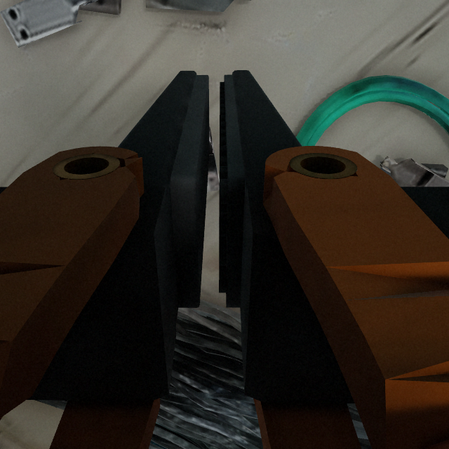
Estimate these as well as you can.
Is the closest approach of the TCP's axis to the green ring at pixel (385, 88) within 3 centimetres?

no

Which way should you move, and how far in each direction, so you point directly at the surface at (382, 144)? Roughly is fine. Say it as you would aloud.

right seven centimetres and down three centimetres

How far ahead of the fingertips, in the direction they point, is the green ring at pixel (385, 88)? Roughly is fine. Say it as you would aloud.

five centimetres

how far in front of the tool tip is the surface at (382, 144), along the approach
Roughly is fine. Say it as you would aloud.

six centimetres

Advance the TCP 10 centimetres along its approach direction: would it remain short of the surface at (23, 84)?

no

Left or right: where is the surface at (156, 97) relative to the jaws?

left

Are the gripper and the surface at (23, 84) aligned to within 3 centimetres?

no

10 centimetres forward along the gripper axis — would that still leave it short of the surface at (156, 97)?

no

